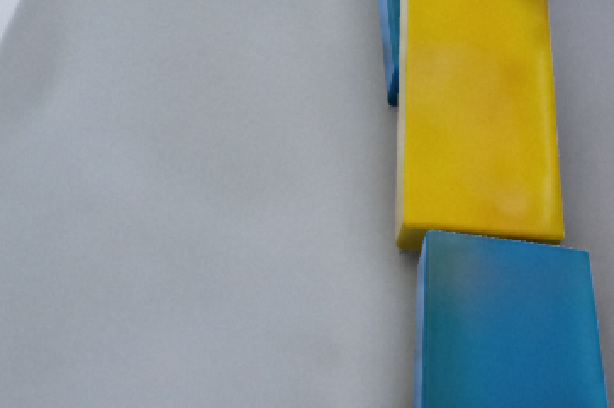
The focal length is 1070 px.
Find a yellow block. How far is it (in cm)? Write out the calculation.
Location: (452, 29)
Endpoints: (398, 104), (554, 104)
Size in the image = 554 - 398 = 156 px
Actual size ≈ 2.2 cm
Depth = focal length · actual size / size in the image = 1070 · 2.2 / 156 = 15.1 cm
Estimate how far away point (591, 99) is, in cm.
17.1
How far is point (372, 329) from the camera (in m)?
0.133
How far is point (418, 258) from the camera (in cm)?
14.3
